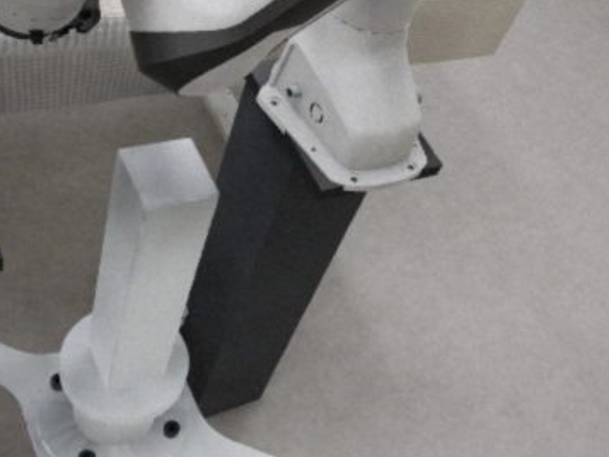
Q: Distance of point (x=391, y=123) from the lens? No need to be exact. Reply in plain English.
A: 90 centimetres or so.
Q: How far away does point (x=200, y=43) sit from the point where this was shot? No need to be exact. Reply in plain English.
A: Around 57 centimetres.
Q: Is it the case that point (x=388, y=87) is closer to the camera than point (x=166, y=404)? Yes or no?
A: yes
